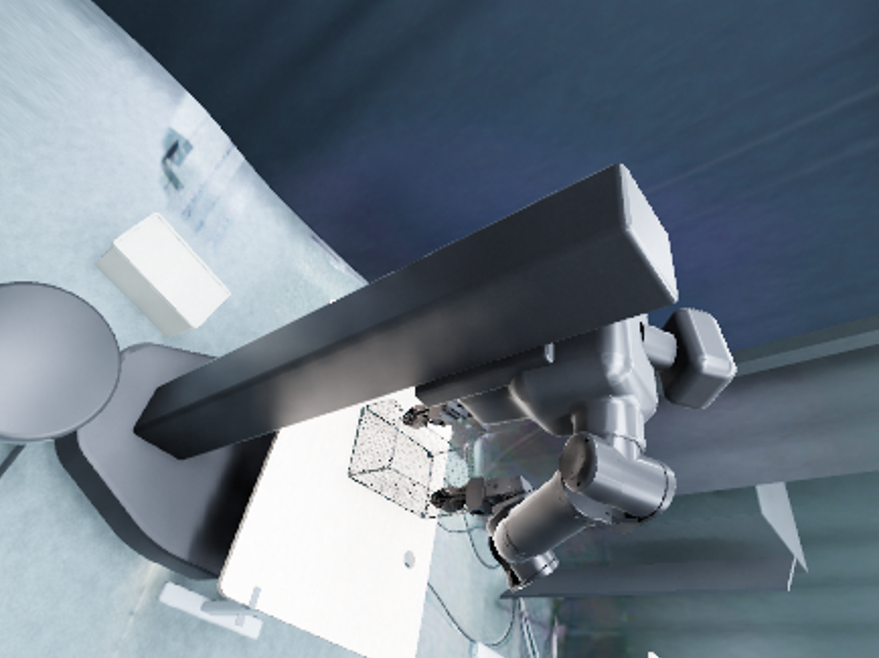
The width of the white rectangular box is 0.3 meters.
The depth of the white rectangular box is 1.7 meters.
